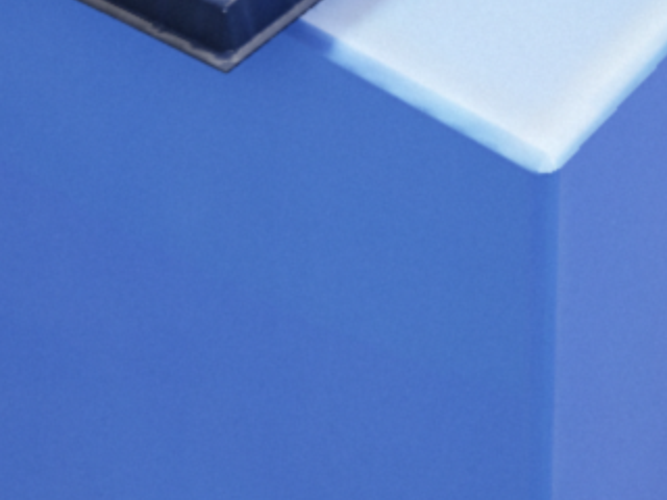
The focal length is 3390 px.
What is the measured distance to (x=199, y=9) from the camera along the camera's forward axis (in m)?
0.777

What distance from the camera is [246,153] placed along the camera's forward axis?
2.717 ft

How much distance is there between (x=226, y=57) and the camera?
777 millimetres

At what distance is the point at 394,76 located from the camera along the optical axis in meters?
0.774

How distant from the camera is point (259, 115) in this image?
0.816 metres

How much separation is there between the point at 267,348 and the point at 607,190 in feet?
0.411

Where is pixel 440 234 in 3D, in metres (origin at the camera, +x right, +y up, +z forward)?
(0.025, 0.004, 0.789)

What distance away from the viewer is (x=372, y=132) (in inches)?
30.98

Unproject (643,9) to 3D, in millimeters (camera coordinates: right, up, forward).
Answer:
(72, 56, 789)

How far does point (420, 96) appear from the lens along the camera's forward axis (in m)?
0.769

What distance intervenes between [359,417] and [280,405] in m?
0.031

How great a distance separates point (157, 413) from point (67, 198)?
0.068 meters

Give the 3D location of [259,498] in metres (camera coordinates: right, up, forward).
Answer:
(-0.020, -0.067, 0.911)

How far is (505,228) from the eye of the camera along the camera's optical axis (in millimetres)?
770

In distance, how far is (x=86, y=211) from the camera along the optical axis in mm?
897
